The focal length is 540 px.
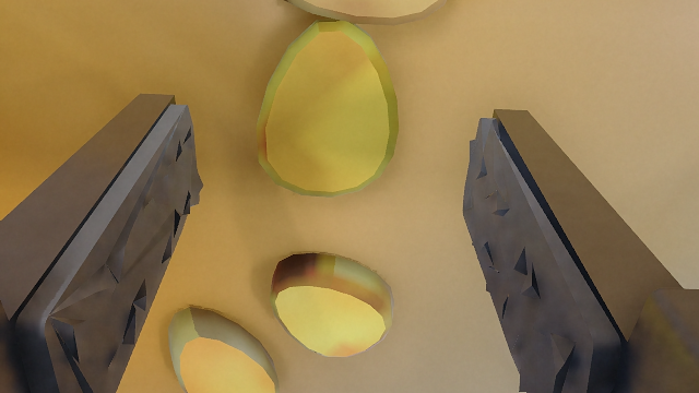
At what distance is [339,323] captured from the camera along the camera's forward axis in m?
0.110

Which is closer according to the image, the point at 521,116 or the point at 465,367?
the point at 521,116

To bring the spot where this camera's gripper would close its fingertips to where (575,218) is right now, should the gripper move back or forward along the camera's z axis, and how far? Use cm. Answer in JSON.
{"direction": "back", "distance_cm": 2.4}

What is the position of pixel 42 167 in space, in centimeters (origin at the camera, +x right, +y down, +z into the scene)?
(-5.6, -0.5, 9.9)

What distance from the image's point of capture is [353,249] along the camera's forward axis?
109 mm

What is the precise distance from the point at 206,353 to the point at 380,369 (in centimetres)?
4.1

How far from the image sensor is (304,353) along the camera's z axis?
125mm

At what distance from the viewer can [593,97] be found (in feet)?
0.300

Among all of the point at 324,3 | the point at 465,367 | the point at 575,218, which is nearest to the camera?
the point at 575,218

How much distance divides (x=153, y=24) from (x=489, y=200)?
59 mm

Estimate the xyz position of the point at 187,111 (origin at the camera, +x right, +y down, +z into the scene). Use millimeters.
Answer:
(-20, -11, 68)

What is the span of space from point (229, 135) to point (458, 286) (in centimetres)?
5.6

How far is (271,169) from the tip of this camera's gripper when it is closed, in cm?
2.1

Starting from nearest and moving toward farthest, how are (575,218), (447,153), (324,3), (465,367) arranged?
(575,218)
(324,3)
(447,153)
(465,367)

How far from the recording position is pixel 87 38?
0.086 m

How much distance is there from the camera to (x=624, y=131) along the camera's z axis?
0.095m

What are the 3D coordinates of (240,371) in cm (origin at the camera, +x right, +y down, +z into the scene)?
(-2.4, 3.8, 11.8)

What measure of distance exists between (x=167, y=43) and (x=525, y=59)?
0.191ft

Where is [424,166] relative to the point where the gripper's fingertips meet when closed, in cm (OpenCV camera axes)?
(1.6, -0.1, 2.6)

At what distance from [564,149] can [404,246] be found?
35 mm

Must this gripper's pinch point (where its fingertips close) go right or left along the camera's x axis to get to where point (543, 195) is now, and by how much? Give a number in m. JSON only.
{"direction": "right", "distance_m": 0.021}

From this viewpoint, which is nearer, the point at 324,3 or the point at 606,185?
the point at 324,3

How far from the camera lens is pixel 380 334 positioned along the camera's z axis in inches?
4.39

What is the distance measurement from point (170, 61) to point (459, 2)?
4.7 centimetres

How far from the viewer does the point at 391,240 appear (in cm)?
10.8

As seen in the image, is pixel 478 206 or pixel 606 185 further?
pixel 606 185

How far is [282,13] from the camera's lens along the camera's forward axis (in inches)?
3.31
